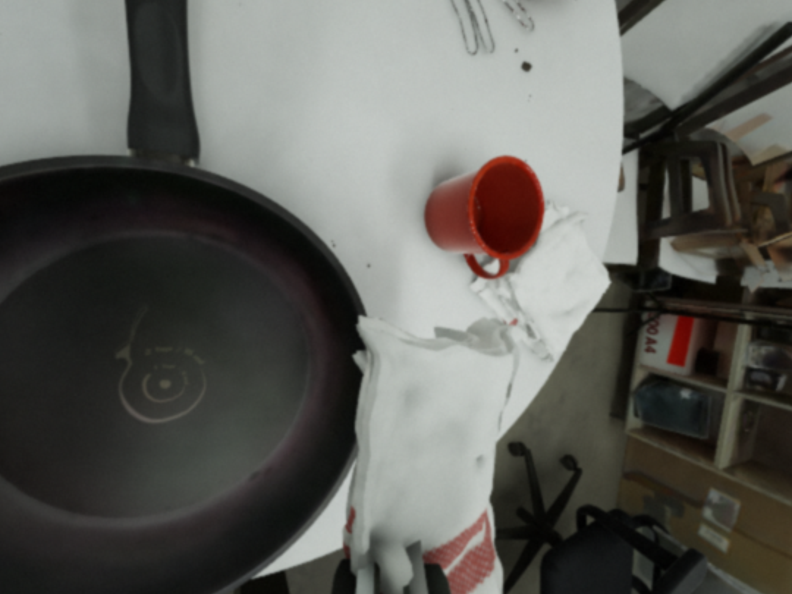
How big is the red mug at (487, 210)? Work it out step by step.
Real size ~ 9.8 cm
Opposite edges: (453, 178), (528, 249)
Size in the image = sqrt((528 - 453)**2 + (249 - 178)**2) = 103 px
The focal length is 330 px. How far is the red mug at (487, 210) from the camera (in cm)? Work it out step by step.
Depth = focal length * real size / size in the image = 330 * 9.8 / 103 = 31.4 cm
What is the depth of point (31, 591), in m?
0.215
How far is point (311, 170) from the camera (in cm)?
30.0
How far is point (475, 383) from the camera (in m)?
0.105
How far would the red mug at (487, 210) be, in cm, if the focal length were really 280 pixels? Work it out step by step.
Depth = focal length * real size / size in the image = 280 * 9.8 / 103 = 26.6 cm
